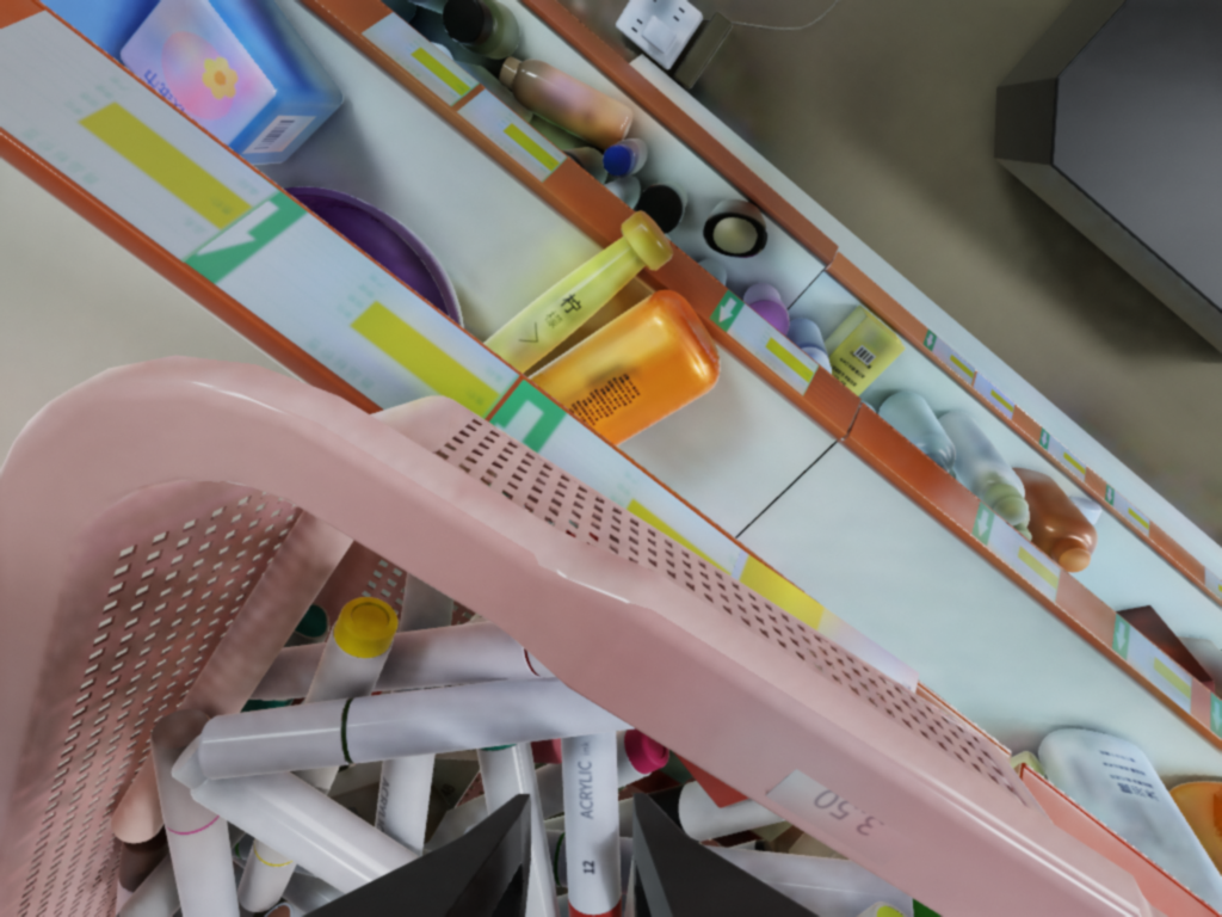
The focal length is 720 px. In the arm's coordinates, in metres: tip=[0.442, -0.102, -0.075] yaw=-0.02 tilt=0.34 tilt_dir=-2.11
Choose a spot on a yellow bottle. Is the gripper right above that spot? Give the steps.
Yellow bottle: at (567, 306)
Going straight down, the gripper lands at: (600, 745)
Offset right in the image ≈ -0.090 m
Offset up in the image ≈ 0.021 m
Image right, in the arm's axes = (cos(yaw), sin(yaw)) = (cos(-0.02), sin(-0.02)) = (1.000, -0.020)
Image up, in the arm's axes = (-sin(yaw), cos(yaw)) = (0.020, 1.000)
Move = offset right · image right + offset up · image up = -0.090 · (1.000, -0.020) + 0.021 · (0.020, 1.000) = (-0.090, 0.023) m
Target = tip + move = (0.442, -0.102) + (-0.090, 0.023) = (0.352, -0.079) m
Distance to move = √((-0.090)² + 0.023²) = 0.093 m
Lined up (within 0.02 m)? 0.093 ≥ 0.02, so no
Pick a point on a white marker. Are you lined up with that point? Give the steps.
White marker: at (368, 652)
Going straight down, the gripper lands at: (600, 745)
Offset right in the image ≈ -0.048 m
Offset up in the image ≈ 0.031 m
Image right, in the arm's axes = (cos(yaw), sin(yaw)) = (cos(-0.02), sin(-0.02)) = (1.000, -0.020)
Image up, in the arm's axes = (-sin(yaw), cos(yaw)) = (0.020, 1.000)
Move = offset right · image right + offset up · image up = -0.048 · (1.000, -0.020) + 0.031 · (0.020, 1.000) = (-0.047, 0.032) m
Target = tip + move = (0.442, -0.102) + (-0.047, 0.032) = (0.395, -0.070) m
Distance to move = √((-0.047)² + 0.032²) = 0.057 m
Lined up (within 0.02 m)? 0.057 ≥ 0.02, so no
